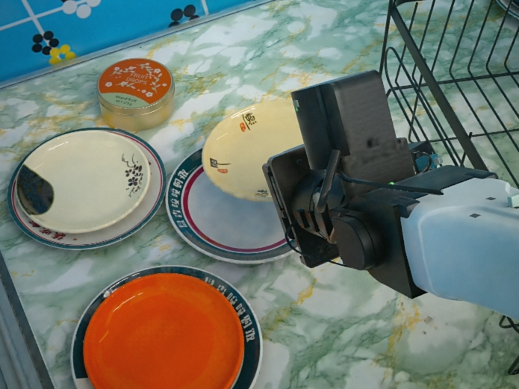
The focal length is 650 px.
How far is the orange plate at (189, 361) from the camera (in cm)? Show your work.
Physical size ~ 15.1 cm
Edges: (83, 340), (244, 340)
Size in pixels = 244 - 83 = 161 px
Depth = focal length * physical size / size in pixels = 650 * 15.1 / 161 = 61.0 cm
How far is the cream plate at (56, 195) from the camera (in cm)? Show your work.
Physical size ~ 15.1 cm
Edges: (17, 198), (149, 165)
Size in pixels = sqrt((149 - 17)**2 + (198 - 165)**2) = 136 px
Depth = focal length * physical size / size in pixels = 650 * 15.1 / 136 = 72.2 cm
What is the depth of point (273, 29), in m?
0.951
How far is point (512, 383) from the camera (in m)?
0.613
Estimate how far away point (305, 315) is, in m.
0.656
